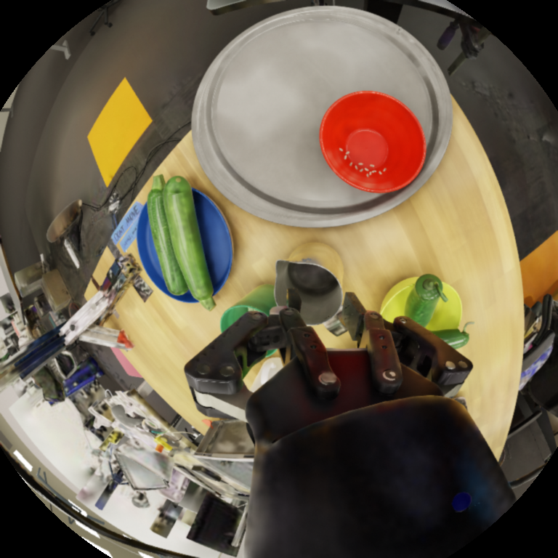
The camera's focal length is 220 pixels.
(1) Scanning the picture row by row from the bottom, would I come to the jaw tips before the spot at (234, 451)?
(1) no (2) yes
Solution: 1
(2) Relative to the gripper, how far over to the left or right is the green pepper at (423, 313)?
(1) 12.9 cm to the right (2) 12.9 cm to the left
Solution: 1
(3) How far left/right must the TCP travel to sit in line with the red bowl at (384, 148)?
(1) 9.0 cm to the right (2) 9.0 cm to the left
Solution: 1
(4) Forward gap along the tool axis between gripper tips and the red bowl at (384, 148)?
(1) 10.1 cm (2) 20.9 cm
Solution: 1
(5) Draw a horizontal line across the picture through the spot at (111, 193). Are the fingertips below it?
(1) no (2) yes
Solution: 2
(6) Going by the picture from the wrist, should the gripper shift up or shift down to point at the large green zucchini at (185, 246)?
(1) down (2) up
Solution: 2
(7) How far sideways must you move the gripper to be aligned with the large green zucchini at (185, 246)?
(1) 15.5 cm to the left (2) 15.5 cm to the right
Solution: 1
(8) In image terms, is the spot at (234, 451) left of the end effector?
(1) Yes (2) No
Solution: 1
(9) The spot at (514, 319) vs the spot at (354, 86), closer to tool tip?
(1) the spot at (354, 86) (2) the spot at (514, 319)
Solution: 1
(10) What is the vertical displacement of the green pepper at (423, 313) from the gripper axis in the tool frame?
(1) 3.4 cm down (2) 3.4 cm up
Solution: 1
